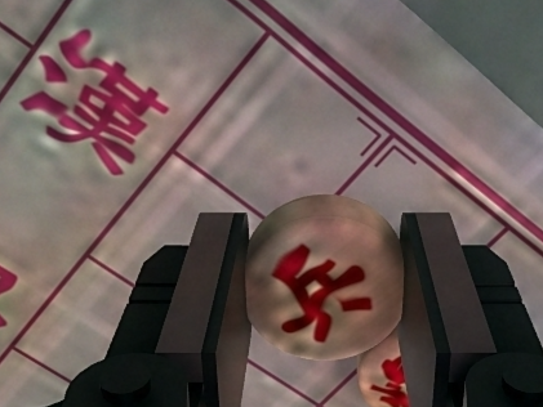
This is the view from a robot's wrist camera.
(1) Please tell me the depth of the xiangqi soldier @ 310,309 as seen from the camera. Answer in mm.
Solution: 121 millimetres.
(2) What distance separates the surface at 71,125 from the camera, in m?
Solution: 0.154 metres.
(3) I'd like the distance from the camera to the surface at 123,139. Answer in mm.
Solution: 155 millimetres.
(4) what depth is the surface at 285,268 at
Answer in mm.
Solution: 118 millimetres.
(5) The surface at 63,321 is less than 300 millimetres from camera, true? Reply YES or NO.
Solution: YES.
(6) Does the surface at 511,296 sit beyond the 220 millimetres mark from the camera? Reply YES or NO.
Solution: NO.
